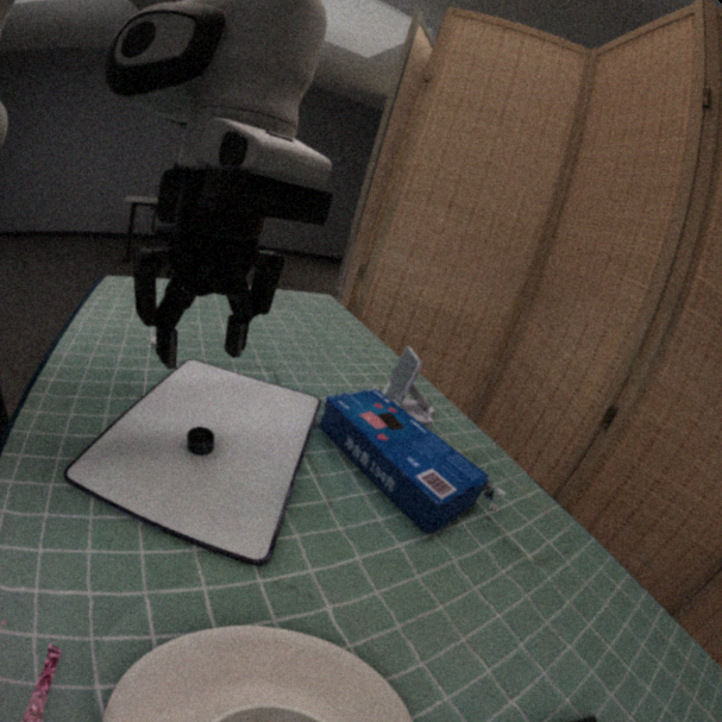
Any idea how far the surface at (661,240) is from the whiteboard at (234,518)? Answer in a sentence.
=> The straight-line distance between the surface at (661,240) and the whiteboard at (234,518) is 74.6 centimetres.
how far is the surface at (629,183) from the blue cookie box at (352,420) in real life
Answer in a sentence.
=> The actual distance between the blue cookie box at (352,420) and the surface at (629,183) is close to 72.1 centimetres.
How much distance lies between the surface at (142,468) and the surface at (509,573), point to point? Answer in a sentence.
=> The vector from the surface at (142,468) to the surface at (509,573) has a length of 39.1 centimetres.
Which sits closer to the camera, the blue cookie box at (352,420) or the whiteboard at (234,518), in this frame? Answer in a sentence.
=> Between the blue cookie box at (352,420) and the whiteboard at (234,518), the lens is nearest to the whiteboard.
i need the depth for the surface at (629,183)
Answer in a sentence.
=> In camera coordinates, the surface at (629,183) has a depth of 51.8 centimetres.
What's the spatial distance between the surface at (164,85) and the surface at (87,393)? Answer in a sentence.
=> The distance from the surface at (164,85) to the surface at (87,393) is 37.4 centimetres.
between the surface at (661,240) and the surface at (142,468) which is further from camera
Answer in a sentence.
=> Of the surface at (661,240) and the surface at (142,468), the more distant from the viewpoint is the surface at (661,240).
